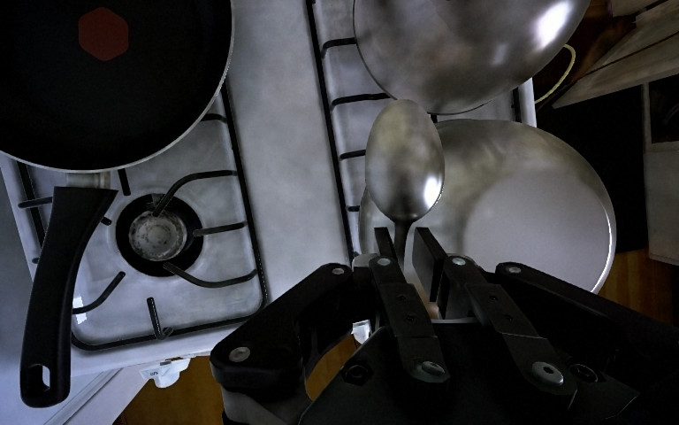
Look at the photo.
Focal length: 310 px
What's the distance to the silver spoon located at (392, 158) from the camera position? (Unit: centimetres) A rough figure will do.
It's about 15 cm away.
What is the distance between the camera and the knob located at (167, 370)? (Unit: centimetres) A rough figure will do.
Roughly 41 cm from the viewpoint.
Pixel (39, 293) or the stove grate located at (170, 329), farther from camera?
The stove grate located at (170, 329) is more distant.
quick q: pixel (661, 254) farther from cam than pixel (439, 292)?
yes
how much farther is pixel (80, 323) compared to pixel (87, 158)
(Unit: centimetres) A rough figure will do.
8 cm behind.
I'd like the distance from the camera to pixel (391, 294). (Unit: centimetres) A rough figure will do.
10 cm, roughly.
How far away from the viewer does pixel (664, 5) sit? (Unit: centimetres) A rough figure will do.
Around 119 cm.
